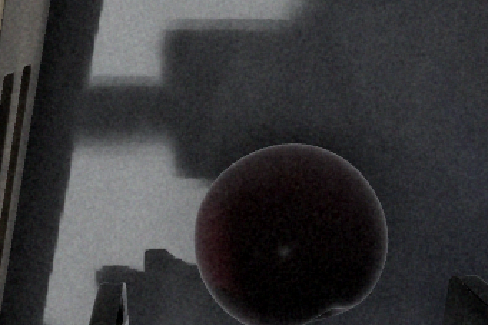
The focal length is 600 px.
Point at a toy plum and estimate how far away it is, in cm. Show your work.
Location: (312, 259)
Opposite edges: (198, 268), (379, 202)
Apparent size = sqrt((379 - 198)^2 + (268 - 202)^2) = 193 px
Actual size: about 5.1 cm
Distance from the camera = focal length * actual size / apparent size = 600 * 5.1 / 193 = 15.9 cm
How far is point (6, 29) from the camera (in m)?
0.125
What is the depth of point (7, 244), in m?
0.188
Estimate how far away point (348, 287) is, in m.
0.154
